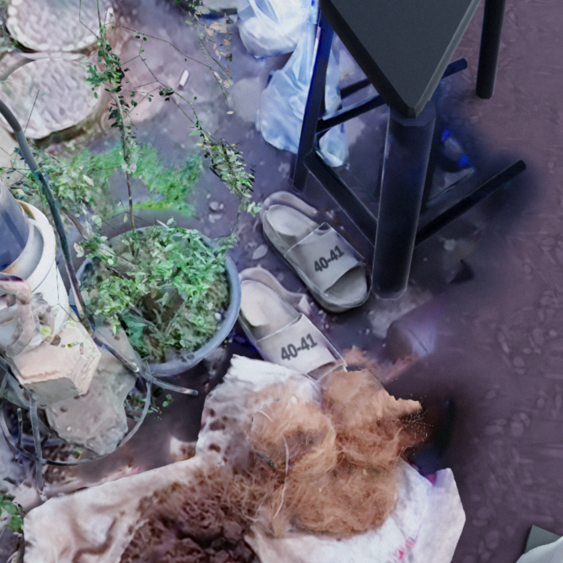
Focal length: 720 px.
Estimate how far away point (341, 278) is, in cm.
139.2
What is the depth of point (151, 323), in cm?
120.7
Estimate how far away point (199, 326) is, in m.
1.235
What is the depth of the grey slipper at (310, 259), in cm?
139.1
